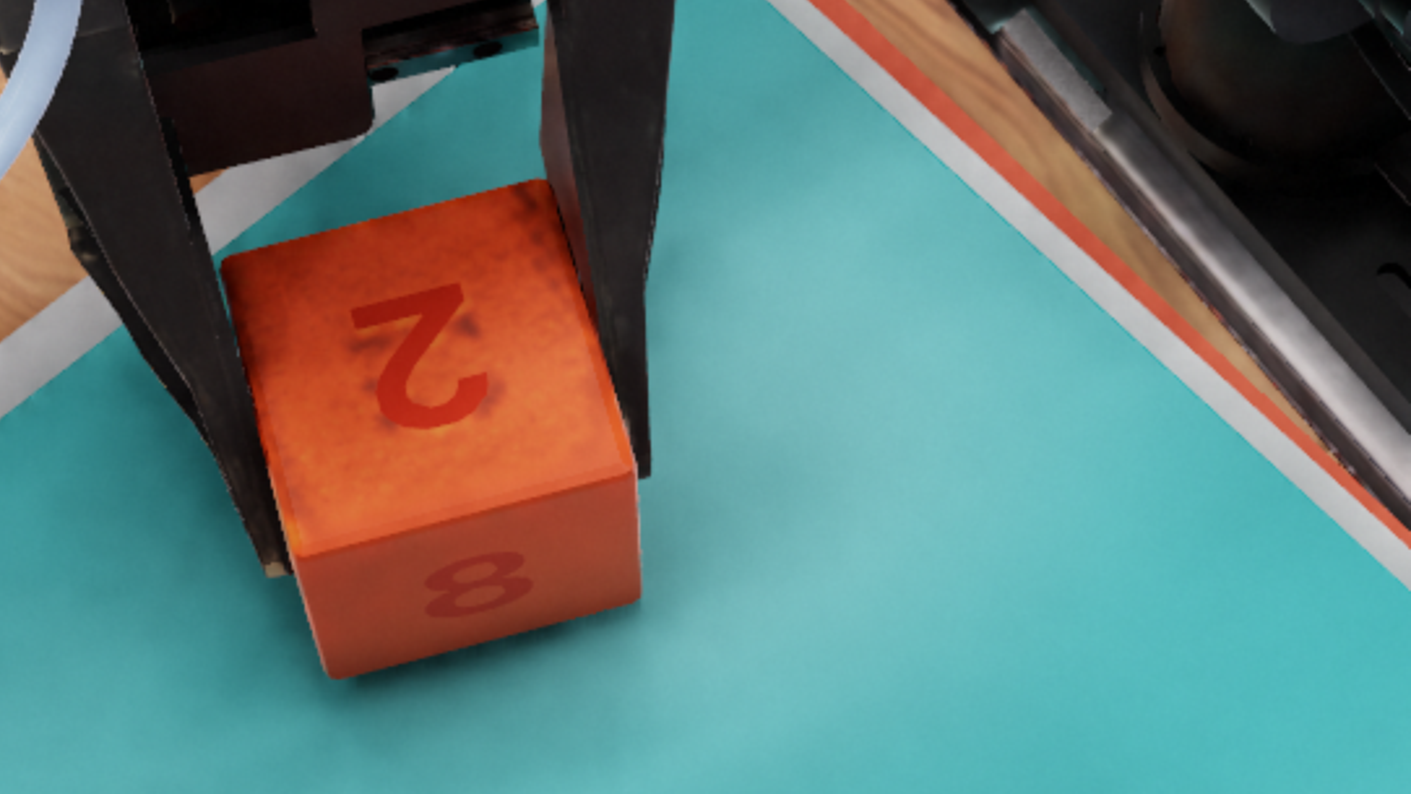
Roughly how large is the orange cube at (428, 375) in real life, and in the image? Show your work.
Real size ≈ 8.2 cm
Endpoints: (389, 216), (494, 637)
Size in pixels = √((494 − 389)² + (637 − 216)²) = 434 px
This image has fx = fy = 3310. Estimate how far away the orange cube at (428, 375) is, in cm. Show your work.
Depth = focal length × real size ÷ size in pixels = 3310 × 8.2 ÷ 434 = 62.5 cm
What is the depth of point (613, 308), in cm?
58.1
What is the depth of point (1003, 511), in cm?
62.7
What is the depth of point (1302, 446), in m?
0.637
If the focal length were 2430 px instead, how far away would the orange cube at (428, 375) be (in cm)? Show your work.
Depth = focal length × real size ÷ size in pixels = 2430 × 8.2 ÷ 434 = 45.9 cm
